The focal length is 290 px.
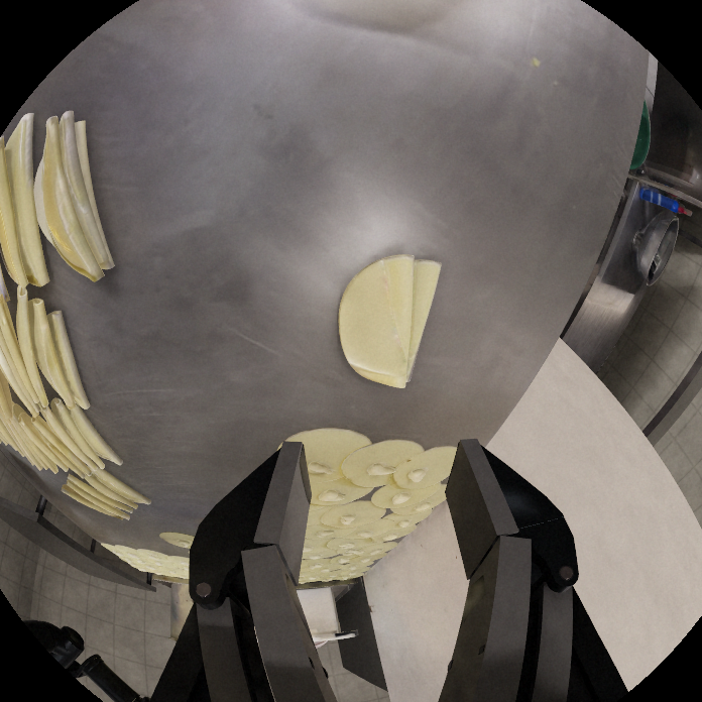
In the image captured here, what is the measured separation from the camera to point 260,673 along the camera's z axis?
0.03m

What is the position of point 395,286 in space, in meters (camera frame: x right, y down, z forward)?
(0.023, -0.033, 0.148)

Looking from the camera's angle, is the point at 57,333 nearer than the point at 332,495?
Yes

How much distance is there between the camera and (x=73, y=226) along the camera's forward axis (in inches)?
3.27

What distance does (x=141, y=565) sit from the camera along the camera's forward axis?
48.3 cm

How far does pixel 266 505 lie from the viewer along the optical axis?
0.206 feet

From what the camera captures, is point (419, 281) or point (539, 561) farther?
point (419, 281)

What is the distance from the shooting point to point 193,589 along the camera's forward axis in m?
0.04

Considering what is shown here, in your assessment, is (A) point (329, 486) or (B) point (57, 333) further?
(A) point (329, 486)

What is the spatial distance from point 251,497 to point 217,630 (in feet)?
0.12

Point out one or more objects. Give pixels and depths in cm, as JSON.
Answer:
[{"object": "folded dough wrapper", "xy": [64, 414], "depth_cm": 15.6}]

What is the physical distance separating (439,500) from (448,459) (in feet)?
0.41

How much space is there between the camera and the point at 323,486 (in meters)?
0.28

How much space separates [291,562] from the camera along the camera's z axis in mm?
61

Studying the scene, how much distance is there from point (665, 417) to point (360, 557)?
138.5 centimetres

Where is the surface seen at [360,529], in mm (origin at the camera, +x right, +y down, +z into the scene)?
(13, 267, 384)

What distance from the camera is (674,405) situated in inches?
26.98

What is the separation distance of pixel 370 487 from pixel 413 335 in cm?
20.4
